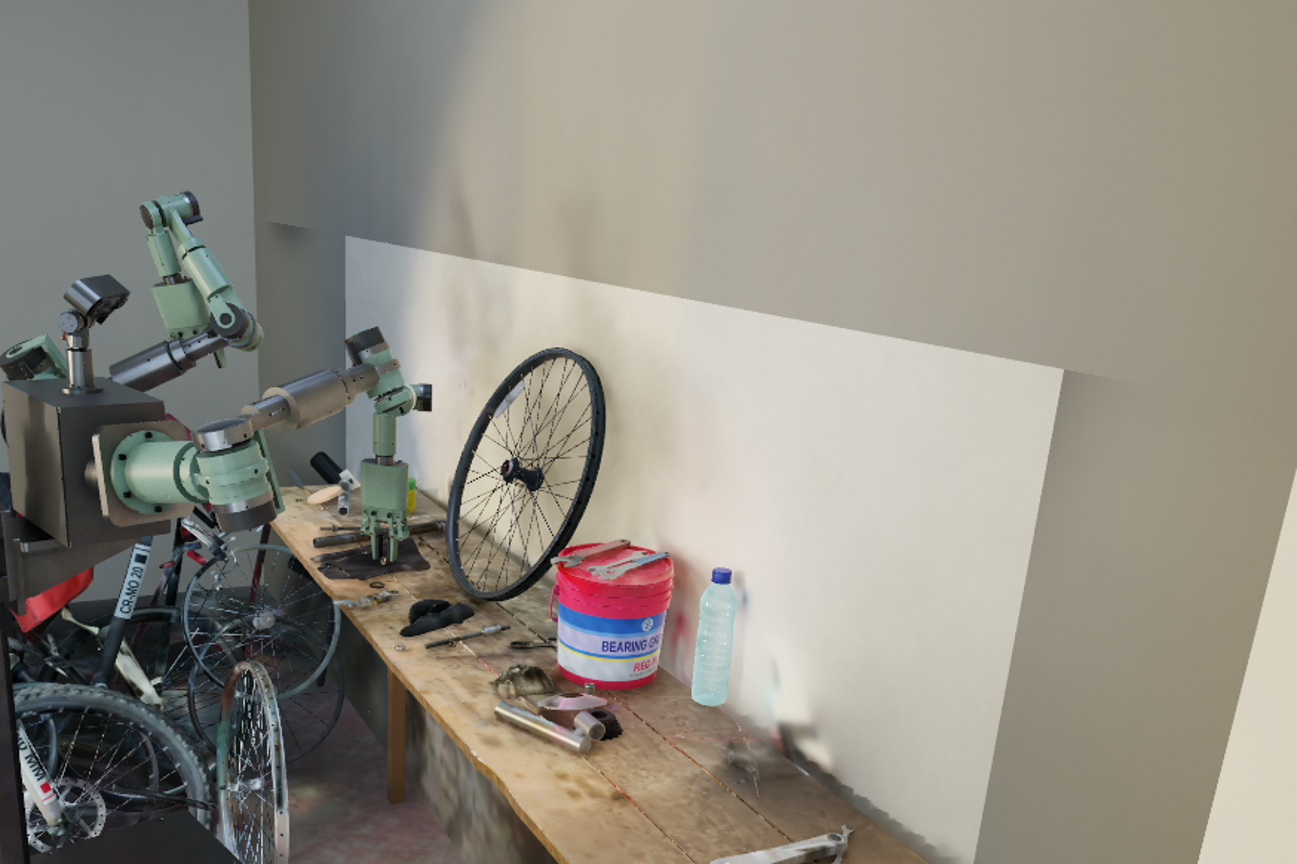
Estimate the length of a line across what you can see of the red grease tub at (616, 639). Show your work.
Actual size ~ 17.2 cm
Opposite edges: (558, 625), (661, 634)
Apparent size = sqrt((661 - 558)**2 + (634 - 625)**2) = 103 px
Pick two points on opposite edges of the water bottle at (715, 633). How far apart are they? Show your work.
Actual size ~ 22.5 cm
Opposite edges: (708, 705), (722, 567)
Apparent size = sqrt((722 - 708)**2 + (705 - 567)**2) = 139 px
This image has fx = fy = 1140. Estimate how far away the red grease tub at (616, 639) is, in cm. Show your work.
Distance from the camera = focal length * actual size / apparent size = 1140 * 17.2 / 103 = 190.4 cm
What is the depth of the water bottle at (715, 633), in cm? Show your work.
Distance from the camera = focal length * actual size / apparent size = 1140 * 22.5 / 139 = 184.5 cm
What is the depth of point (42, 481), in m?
1.840
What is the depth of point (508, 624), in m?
2.127
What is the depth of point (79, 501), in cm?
179.2
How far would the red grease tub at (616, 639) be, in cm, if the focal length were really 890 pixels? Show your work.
Distance from the camera = focal length * actual size / apparent size = 890 * 17.2 / 103 = 148.6 cm
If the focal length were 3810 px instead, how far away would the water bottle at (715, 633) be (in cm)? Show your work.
Distance from the camera = focal length * actual size / apparent size = 3810 * 22.5 / 139 = 616.7 cm
